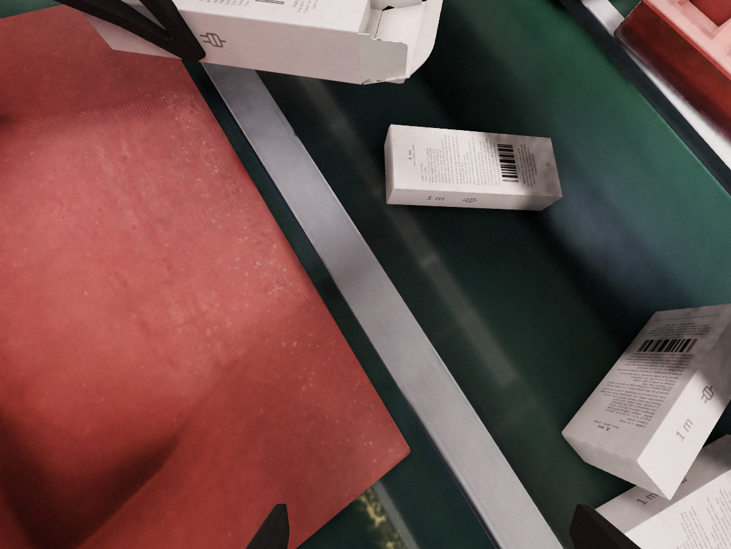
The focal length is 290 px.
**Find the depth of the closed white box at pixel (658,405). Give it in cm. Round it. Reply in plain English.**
Estimated at 19 cm.

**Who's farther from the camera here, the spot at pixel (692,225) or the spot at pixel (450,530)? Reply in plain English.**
The spot at pixel (692,225), by depth.

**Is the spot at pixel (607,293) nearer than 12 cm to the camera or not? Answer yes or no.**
no

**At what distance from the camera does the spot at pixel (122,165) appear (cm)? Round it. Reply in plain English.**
The camera is 24 cm from the spot at pixel (122,165).

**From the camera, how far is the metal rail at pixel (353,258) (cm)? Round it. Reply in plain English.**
It's 24 cm away.

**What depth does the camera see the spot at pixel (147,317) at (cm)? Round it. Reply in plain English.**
Approximately 21 cm.

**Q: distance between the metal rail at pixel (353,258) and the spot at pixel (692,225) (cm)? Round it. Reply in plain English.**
My estimate is 37 cm.

